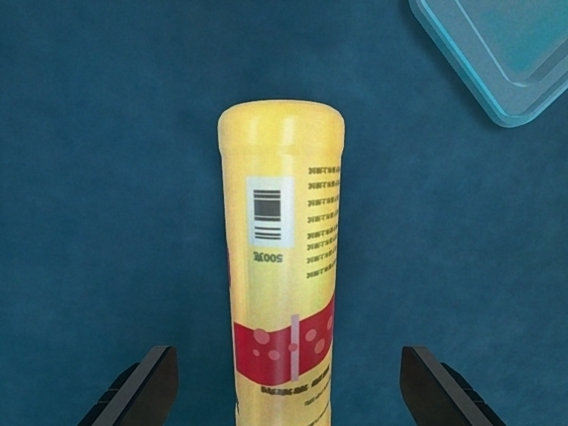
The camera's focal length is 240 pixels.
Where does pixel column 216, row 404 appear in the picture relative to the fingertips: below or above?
below
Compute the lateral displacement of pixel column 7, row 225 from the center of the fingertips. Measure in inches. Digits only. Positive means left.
+6.8
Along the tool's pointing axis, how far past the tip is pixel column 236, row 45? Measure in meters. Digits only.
0.059
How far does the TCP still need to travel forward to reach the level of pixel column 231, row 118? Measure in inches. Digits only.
0.4
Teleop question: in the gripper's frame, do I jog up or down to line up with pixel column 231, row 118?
up
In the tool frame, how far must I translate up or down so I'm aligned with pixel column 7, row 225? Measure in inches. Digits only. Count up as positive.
+1.7
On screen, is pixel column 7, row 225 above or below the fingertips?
above
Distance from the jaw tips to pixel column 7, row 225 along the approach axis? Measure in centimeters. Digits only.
5.6
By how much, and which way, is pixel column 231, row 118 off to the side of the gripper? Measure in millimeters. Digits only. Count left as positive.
+23
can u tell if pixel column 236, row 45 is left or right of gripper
left
